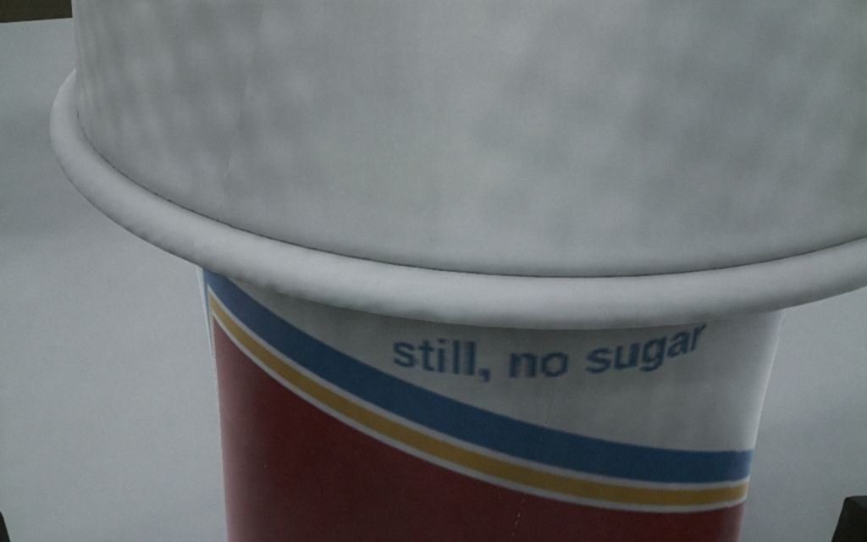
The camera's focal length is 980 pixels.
What's the spacing between the jaw tips and the surface at (x=58, y=470) in inches? Roughly is fine. Don't use digits. -> five inches
The surface at (x=131, y=263): nearer than 10 inches to the end effector's fingertips? Yes or no? -> yes
Can you tell how far the surface at (x=23, y=333) is from the camera in inches? Roughly is fine. Don't use digits. -> ten inches
Lateral shift needed to align the end effector with the surface at (x=23, y=333) in inches? Roughly is fine. Don't use digits. -> four inches to the left
